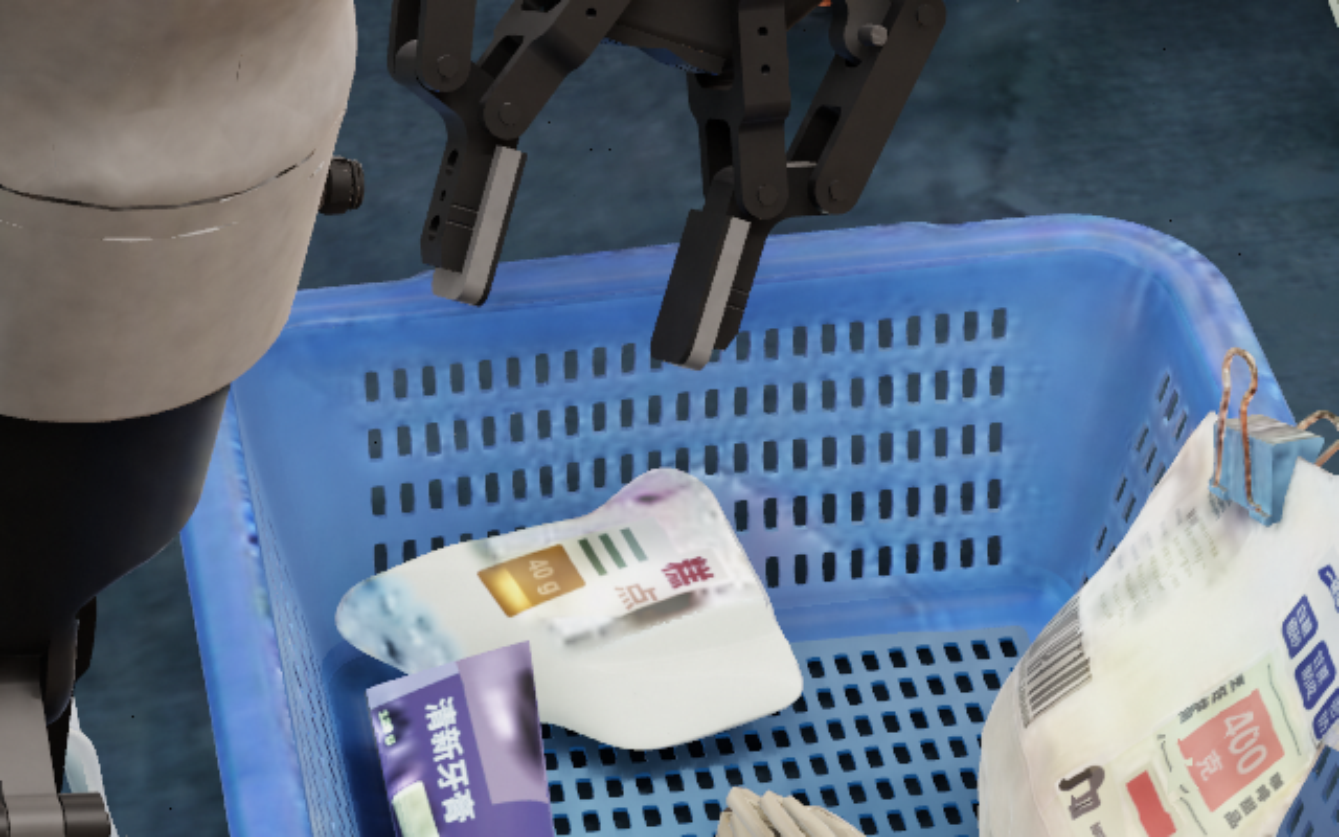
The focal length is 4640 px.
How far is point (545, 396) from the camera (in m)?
1.182
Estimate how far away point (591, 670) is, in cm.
117.0
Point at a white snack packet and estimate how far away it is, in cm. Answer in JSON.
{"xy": [691, 643], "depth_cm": 117.5}
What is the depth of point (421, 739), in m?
1.135
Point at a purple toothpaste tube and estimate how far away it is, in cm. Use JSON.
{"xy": [490, 750], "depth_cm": 112.8}
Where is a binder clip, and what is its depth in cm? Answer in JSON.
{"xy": [1239, 476], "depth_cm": 106.9}
